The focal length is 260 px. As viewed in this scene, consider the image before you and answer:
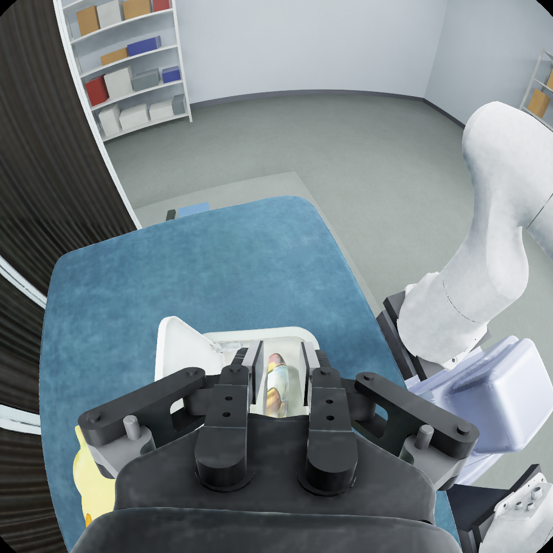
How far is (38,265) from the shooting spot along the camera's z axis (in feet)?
2.479

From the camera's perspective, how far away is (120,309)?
461mm

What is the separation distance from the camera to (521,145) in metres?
0.143

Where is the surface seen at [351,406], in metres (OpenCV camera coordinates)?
(0.032, 0.055, 0.098)

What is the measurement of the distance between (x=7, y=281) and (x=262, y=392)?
3.412 ft

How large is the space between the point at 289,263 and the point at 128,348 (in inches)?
13.98

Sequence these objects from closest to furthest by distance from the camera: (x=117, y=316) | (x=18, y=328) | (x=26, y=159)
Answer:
(x=117, y=316), (x=26, y=159), (x=18, y=328)

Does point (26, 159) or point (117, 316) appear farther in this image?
point (26, 159)

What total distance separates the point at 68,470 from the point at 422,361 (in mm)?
677

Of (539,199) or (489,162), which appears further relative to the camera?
(489,162)

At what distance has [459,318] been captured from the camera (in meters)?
0.298

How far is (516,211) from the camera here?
0.582ft

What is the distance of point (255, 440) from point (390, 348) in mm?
467

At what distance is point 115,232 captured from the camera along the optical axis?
3.615ft

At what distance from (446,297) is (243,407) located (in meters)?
0.343

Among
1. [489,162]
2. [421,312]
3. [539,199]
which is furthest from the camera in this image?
[421,312]

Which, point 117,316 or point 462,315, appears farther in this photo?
point 117,316

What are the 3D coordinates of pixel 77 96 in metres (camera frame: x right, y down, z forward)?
(-0.730, -0.659, 0.598)

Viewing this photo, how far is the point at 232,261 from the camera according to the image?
52.8 centimetres

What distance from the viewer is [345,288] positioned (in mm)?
496

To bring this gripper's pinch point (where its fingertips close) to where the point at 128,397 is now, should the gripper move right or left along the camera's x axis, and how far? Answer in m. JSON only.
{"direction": "left", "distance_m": 0.057}

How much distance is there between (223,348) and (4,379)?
33.75 inches

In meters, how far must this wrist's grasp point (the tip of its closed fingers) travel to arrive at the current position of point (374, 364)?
0.330

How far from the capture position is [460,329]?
31.0 cm

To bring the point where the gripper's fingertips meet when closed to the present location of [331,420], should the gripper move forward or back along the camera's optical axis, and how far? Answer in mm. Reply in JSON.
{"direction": "back", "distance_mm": 79}

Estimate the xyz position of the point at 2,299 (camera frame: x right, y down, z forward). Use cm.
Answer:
(-98.3, 8.3, 56.7)

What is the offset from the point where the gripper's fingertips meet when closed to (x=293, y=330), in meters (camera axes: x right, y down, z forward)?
(0.015, 0.008, 0.127)
